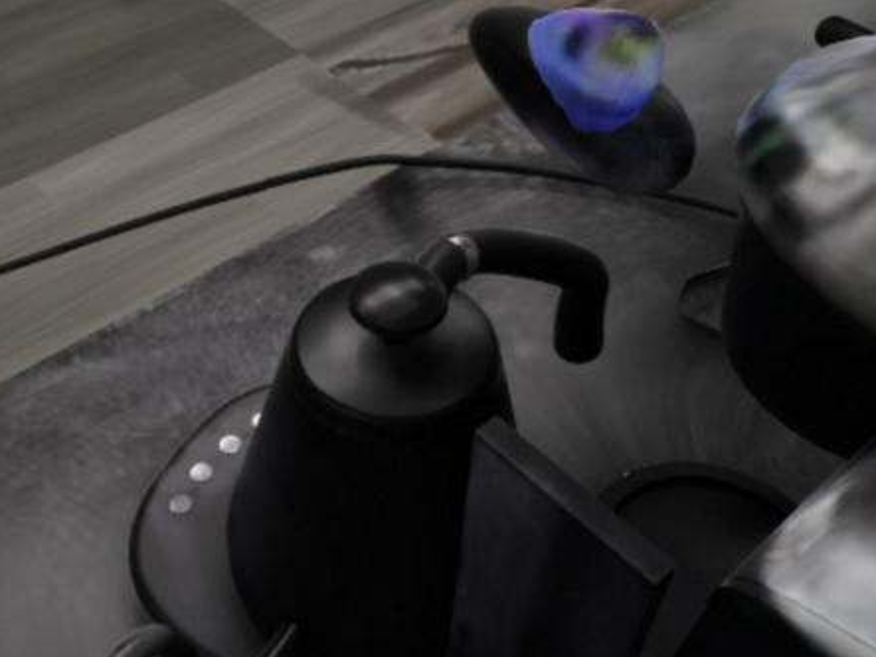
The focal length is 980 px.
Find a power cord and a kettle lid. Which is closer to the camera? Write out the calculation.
Power cord: at (222, 196), depth ≈ 70.5 cm
Kettle lid: at (396, 363), depth ≈ 33.3 cm
Compare the depths: 33.3 < 70.5
Closer: kettle lid
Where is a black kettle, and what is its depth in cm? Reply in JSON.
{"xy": [352, 616], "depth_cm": 36.8}
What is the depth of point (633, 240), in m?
0.631
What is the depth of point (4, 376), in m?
1.673
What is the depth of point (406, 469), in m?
0.328
